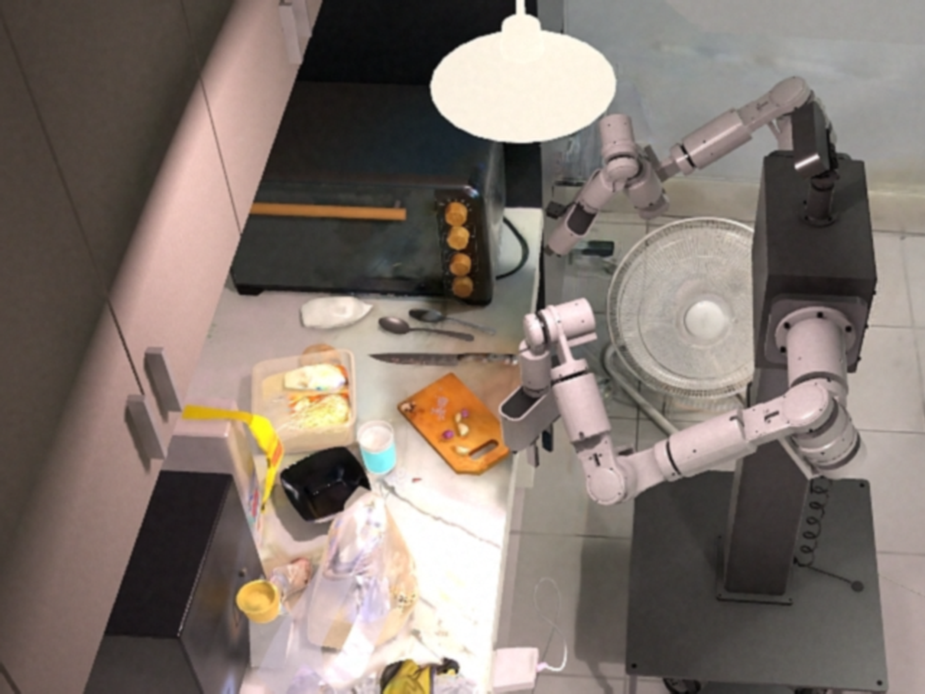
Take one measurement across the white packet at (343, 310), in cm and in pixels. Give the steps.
True span: about 14.3 cm
Edge pixels: (302, 315), (371, 307)
Span in pixels = sqrt((371 - 302)^2 + (315 - 307)^2) = 69 px
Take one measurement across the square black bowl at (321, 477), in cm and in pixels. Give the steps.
True span: about 14.3 cm
Edge pixels: (290, 502), (361, 467)
Span in pixels = sqrt((361 - 290)^2 + (502 - 467)^2) = 79 px
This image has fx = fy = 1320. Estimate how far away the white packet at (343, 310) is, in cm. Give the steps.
Depth = focal length * true span / span in pixels = 1320 * 14.3 / 69 = 273.6 cm
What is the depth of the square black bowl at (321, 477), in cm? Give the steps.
Depth = focal length * true span / span in pixels = 1320 * 14.3 / 79 = 238.9 cm
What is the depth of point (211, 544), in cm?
198.8
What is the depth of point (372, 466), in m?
2.461
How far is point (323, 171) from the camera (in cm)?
256.2
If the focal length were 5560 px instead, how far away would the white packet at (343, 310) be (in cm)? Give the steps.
Depth = focal length * true span / span in pixels = 5560 * 14.3 / 69 = 1152.3 cm
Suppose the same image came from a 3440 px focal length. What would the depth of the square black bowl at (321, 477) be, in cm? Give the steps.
Depth = focal length * true span / span in pixels = 3440 * 14.3 / 79 = 622.7 cm
